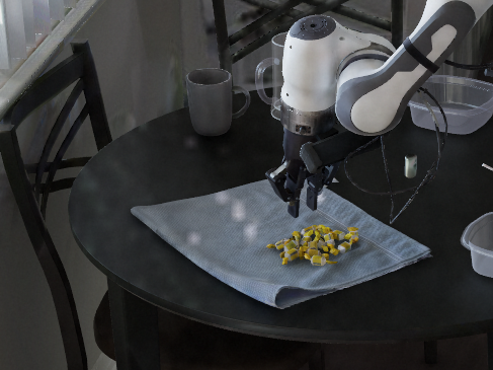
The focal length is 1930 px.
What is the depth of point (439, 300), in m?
3.026
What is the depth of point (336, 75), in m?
2.969
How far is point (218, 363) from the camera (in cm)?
344.6
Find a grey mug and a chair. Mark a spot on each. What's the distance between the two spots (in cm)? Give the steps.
Grey mug: at (211, 122), depth ≈ 362.2 cm
Chair: at (87, 81), depth ≈ 373.6 cm
Gap in the image plane ≈ 26.1 cm
Depth gap = 373.6 - 362.2 = 11.4 cm
Total distance = sqrt(gap in the image plane^2 + depth gap^2) = sqrt(26.1^2 + 11.4^2) = 28.5 cm
